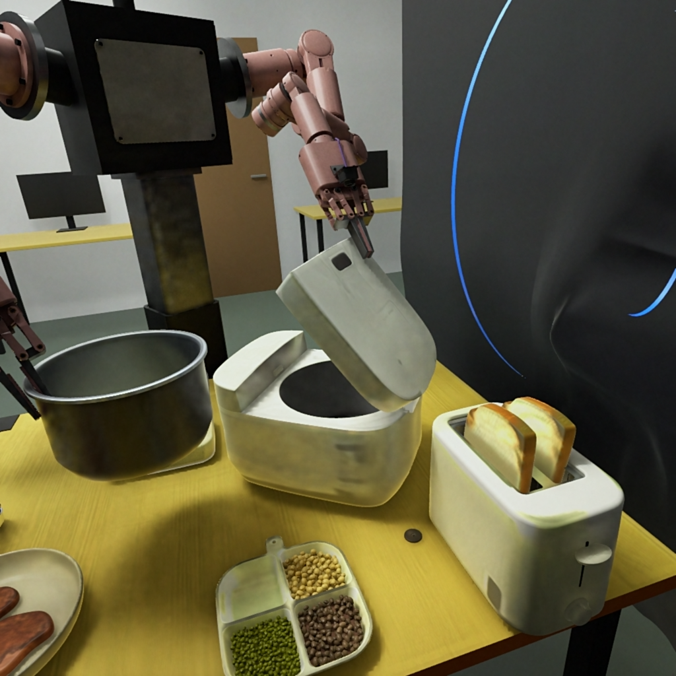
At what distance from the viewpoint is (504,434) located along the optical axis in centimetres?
52.8

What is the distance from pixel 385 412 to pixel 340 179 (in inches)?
14.02

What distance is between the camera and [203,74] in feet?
3.208

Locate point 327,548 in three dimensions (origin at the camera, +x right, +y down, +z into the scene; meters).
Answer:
(-0.013, 0.274, 0.616)

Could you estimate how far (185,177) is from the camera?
40.58 inches

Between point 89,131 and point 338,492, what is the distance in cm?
78.4

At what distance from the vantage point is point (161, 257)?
1.036 metres

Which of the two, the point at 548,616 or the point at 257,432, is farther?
the point at 257,432

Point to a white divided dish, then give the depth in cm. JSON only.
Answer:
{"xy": [250, 598], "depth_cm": 57.0}

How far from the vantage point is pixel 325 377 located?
0.843 m

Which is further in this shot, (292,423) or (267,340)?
(267,340)

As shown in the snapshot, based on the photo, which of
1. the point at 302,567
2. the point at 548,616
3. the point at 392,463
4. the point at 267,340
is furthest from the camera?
the point at 267,340

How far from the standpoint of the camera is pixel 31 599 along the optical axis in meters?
0.582

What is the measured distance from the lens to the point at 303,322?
58.4cm

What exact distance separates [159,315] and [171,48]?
1.805 ft

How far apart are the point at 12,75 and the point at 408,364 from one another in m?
0.801

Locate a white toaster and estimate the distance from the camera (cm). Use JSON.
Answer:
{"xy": [554, 531], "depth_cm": 44.5}

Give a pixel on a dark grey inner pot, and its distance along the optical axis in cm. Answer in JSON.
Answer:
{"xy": [113, 403], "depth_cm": 49.7}

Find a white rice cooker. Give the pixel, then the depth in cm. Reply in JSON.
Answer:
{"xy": [338, 408], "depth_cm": 87.2}

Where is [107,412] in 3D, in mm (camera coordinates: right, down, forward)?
(-243, 78, 498)

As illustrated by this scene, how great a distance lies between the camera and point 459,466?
0.551 metres
